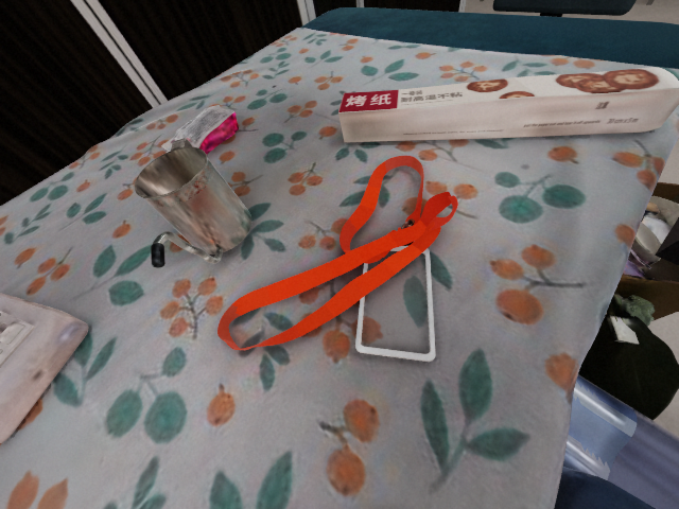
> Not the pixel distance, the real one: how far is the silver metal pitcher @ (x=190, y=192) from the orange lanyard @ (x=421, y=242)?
About 20.0 centimetres.
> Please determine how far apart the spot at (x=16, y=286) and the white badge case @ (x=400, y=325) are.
About 44.4 centimetres.
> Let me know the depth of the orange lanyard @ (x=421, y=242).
About 22.3 centimetres.
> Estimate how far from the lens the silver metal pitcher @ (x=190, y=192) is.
About 21.1 centimetres.
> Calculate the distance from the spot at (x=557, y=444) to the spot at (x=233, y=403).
About 21.1 centimetres.
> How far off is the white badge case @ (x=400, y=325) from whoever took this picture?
About 19.5 centimetres.
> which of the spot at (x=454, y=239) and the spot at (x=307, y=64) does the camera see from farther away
The spot at (x=307, y=64).
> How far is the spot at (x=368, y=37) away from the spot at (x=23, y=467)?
About 75.3 centimetres.
